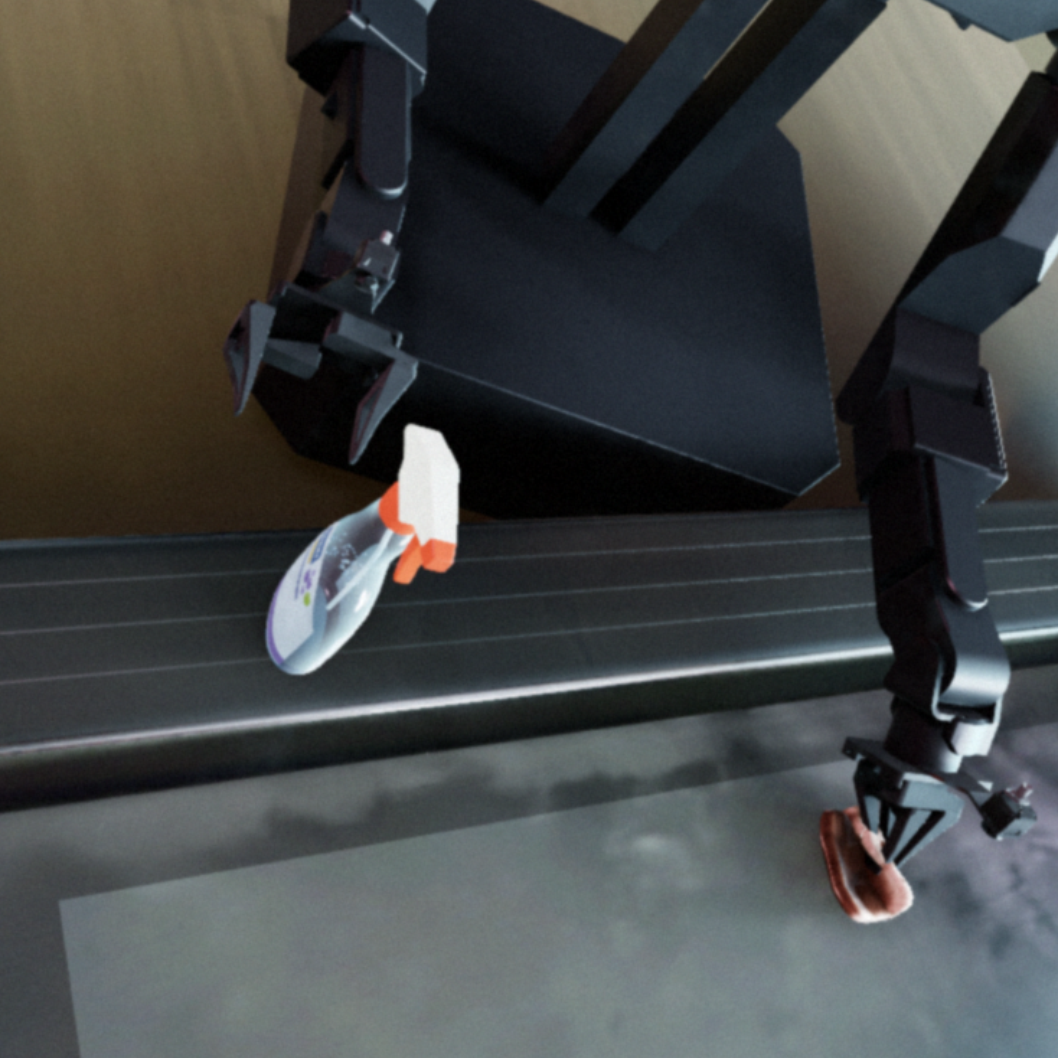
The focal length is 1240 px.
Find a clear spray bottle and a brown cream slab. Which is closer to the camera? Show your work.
Clear spray bottle: at (353, 562), depth ~ 80.8 cm
Brown cream slab: at (856, 890), depth ~ 100.8 cm
Comparison: 80.8 < 100.8
Closer to the camera: clear spray bottle
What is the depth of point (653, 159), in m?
1.328
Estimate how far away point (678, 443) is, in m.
1.246
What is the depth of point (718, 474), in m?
1.266
